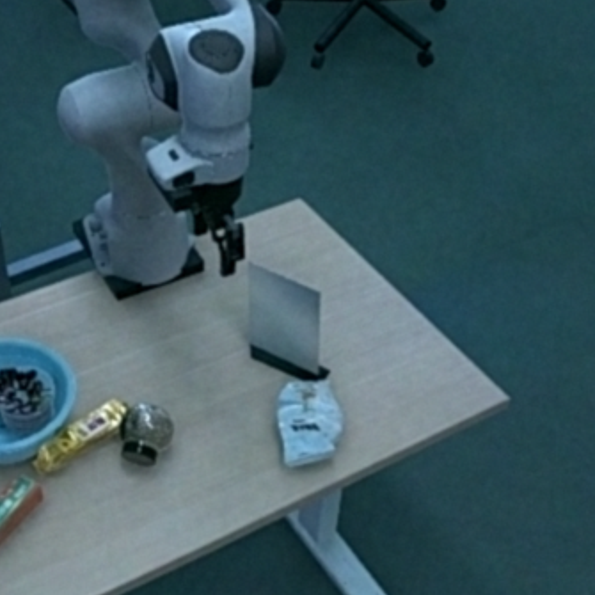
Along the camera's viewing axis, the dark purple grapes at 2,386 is 5.6 feet out.
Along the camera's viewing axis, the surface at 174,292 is 6.5 feet out.
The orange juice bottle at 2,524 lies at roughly 5.2 feet from the camera.
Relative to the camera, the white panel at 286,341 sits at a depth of 6.0 feet.
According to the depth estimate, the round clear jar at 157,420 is 5.5 feet from the camera.
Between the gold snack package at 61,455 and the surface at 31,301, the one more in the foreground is the gold snack package at 61,455.
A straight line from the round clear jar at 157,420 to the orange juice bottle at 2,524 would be 0.9 feet long.
